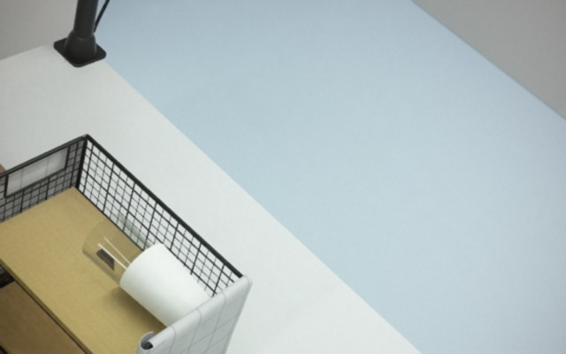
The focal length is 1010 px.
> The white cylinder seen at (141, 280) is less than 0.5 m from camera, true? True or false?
false
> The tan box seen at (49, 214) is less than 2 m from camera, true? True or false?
true
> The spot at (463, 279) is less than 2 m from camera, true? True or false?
false
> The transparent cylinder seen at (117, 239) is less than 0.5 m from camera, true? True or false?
false
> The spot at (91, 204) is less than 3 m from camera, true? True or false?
true
